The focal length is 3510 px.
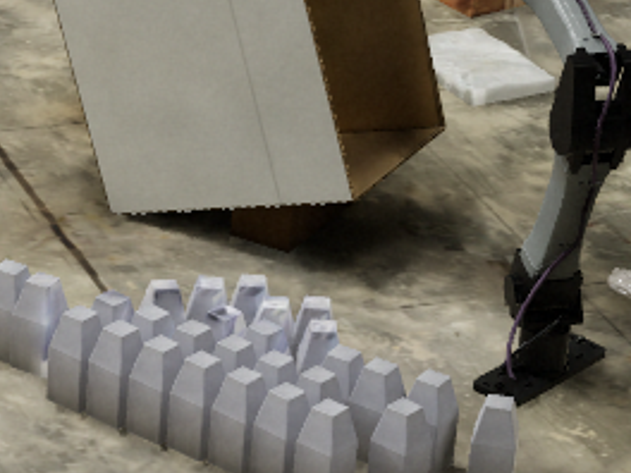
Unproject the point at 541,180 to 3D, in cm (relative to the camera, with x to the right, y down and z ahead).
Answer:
(31.3, -7.8, 488.5)

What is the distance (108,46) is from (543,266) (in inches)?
26.73

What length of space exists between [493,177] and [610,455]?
752mm

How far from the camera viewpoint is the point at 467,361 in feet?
14.427

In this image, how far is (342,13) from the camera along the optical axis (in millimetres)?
4705

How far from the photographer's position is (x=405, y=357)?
14.419ft

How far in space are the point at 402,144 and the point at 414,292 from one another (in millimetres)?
226

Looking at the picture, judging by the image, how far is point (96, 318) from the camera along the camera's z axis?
13.712 ft

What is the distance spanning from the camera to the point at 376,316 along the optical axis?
448.5 cm

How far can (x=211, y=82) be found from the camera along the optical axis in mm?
4520

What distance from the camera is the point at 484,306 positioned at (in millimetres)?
4533

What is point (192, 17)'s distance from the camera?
449.3 cm

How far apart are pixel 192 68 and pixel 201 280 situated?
1.209 feet

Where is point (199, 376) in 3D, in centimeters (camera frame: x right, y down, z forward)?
(-13.5, 16.3, 408.7)

